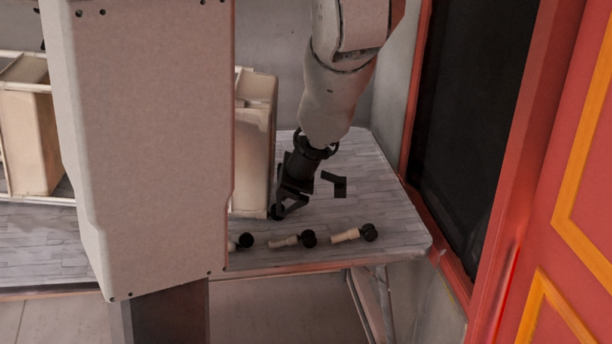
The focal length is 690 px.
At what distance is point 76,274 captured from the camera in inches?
48.86

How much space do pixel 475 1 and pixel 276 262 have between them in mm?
600

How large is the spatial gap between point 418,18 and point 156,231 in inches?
31.95

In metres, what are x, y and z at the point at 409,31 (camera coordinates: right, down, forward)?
(0.222, -0.300, 1.482)

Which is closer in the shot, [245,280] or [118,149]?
[118,149]

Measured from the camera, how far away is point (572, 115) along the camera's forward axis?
979 mm

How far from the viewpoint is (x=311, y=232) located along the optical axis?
1.34m

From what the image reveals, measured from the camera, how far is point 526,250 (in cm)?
112.7

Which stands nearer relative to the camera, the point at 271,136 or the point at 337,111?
the point at 337,111

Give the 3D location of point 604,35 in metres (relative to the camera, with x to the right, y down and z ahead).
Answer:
(0.381, -0.174, 0.886)

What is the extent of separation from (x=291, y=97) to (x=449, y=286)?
0.64 metres

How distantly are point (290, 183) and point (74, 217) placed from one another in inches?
17.60

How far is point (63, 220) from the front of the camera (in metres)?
1.38

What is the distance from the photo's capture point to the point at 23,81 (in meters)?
1.31

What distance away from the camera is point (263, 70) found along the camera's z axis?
1.66 meters

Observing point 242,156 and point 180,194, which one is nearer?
point 180,194

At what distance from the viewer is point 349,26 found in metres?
0.82

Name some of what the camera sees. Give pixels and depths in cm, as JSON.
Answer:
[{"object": "caster wheel", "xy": [372, 233], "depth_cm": 134.8}]
